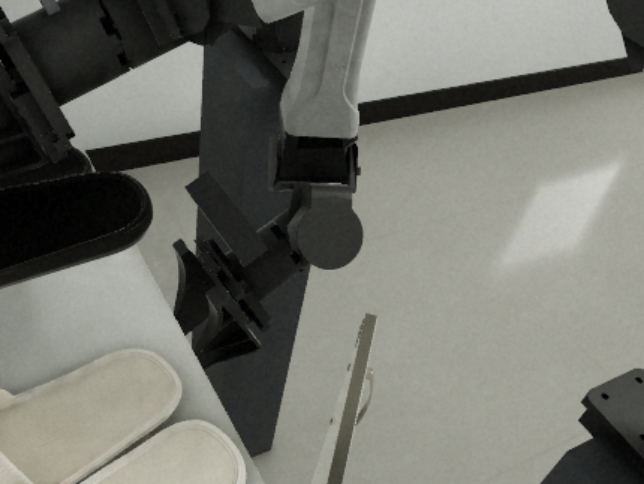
**Give the depth of the surface at <327, 277> relative to the camera.**
192 cm

**The surface at <471, 177> — depth?**
241 cm

**How big is the depth gap between the surface at <569, 243> and the surface at <334, 468>?**
172 cm

**Let me know the depth of the surface at <536, 228>.**
226 cm

**Which lies at a shorter distance from the camera: the surface at <538, 264> or the surface at <270, 358>?**
The surface at <270, 358>

**Between the surface at <270, 358> and the surface at <536, 228>, how far is it?**
133 cm

